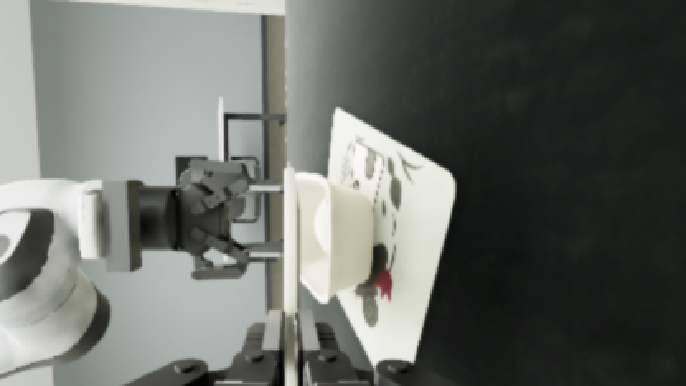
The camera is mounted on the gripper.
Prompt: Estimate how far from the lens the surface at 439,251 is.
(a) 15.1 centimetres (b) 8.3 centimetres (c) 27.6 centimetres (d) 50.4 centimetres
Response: (c) 27.6 centimetres

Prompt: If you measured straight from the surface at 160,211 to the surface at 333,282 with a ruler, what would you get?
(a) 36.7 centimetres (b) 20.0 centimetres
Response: (b) 20.0 centimetres

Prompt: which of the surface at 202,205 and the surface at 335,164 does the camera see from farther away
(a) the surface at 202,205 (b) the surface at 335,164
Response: (b) the surface at 335,164

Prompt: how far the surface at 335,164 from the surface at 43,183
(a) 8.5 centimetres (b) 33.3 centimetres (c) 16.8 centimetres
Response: (b) 33.3 centimetres

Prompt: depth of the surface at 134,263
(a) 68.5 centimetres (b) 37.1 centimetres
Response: (b) 37.1 centimetres

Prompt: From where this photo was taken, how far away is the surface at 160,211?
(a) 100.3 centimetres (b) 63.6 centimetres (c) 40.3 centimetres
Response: (c) 40.3 centimetres

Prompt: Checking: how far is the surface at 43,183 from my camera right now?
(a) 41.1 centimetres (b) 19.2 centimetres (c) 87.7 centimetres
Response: (a) 41.1 centimetres

